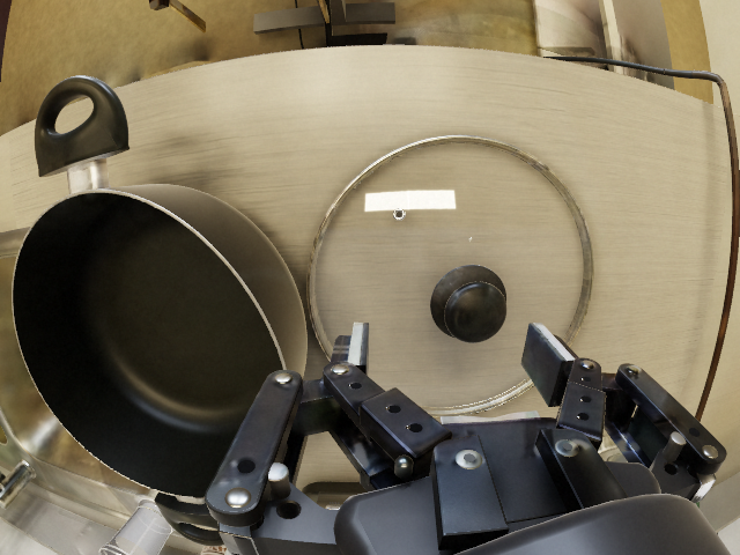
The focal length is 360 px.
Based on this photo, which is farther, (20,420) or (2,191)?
(20,420)

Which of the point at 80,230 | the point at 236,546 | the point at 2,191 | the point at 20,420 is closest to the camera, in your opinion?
the point at 236,546

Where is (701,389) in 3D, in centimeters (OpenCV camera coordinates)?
(45.6, 15.3, 33.5)

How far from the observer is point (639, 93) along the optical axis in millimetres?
238

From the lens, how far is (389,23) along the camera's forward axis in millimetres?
995

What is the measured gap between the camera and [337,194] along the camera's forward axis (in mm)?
272

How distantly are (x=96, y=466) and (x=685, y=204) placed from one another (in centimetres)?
88.5

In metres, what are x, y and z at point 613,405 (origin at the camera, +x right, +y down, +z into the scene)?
(0.091, 0.048, 0.109)

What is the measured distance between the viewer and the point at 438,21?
1011 mm

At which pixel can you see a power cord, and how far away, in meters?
(727, 304), 0.245 meters

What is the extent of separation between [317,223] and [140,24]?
1.463 m

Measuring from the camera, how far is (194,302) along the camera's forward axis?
0.966ft

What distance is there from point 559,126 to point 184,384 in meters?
0.417

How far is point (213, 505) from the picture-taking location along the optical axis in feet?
0.200

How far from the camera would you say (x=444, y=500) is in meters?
0.062

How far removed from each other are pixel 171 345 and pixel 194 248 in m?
0.102

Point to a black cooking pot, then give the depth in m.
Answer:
(125, 326), 0.303 m

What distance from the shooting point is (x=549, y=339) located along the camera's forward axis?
13.9 cm

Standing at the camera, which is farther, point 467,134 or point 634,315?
point 634,315
